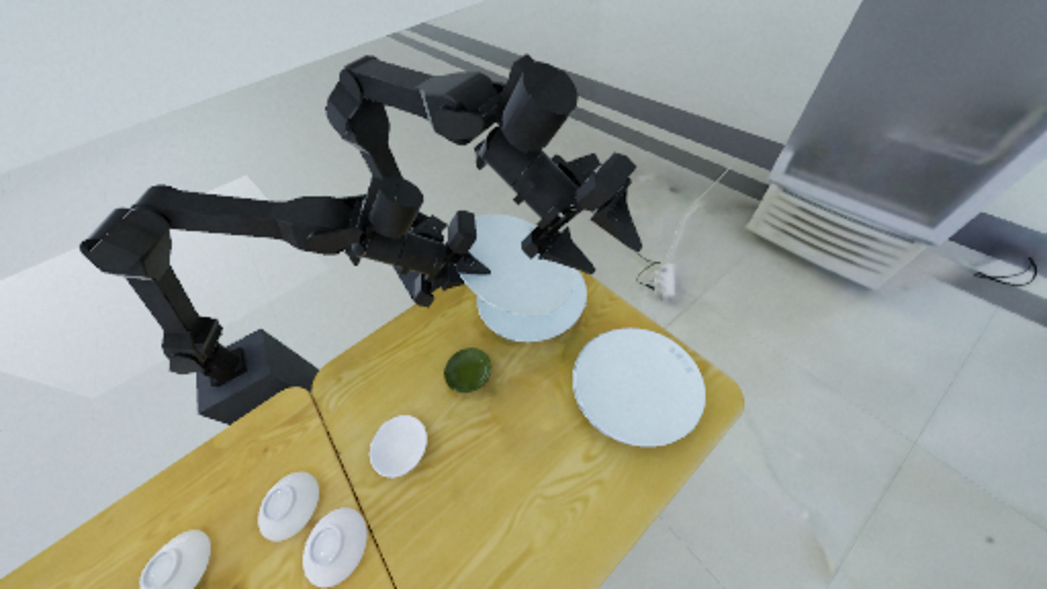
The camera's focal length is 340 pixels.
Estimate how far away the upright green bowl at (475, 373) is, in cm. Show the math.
Actual span ~ 8.8 cm
Edge pixels: (450, 388), (484, 353)
Span in pixels = sqrt((484 - 450)**2 + (388 - 353)**2) = 49 px
Distance from the camera = focal length * actual span / span in pixels = 340 * 8.8 / 49 = 61.1 cm
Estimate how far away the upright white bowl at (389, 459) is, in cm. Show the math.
Actual span ~ 8.7 cm
Edge pixels: (380, 428), (415, 464)
Span in pixels = sqrt((415 - 380)**2 + (464 - 428)**2) = 50 px
Distance from the camera = focal length * actual span / span in pixels = 340 * 8.7 / 50 = 59.2 cm
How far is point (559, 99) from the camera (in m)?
0.312
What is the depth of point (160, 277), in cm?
48.7
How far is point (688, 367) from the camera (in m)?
0.569
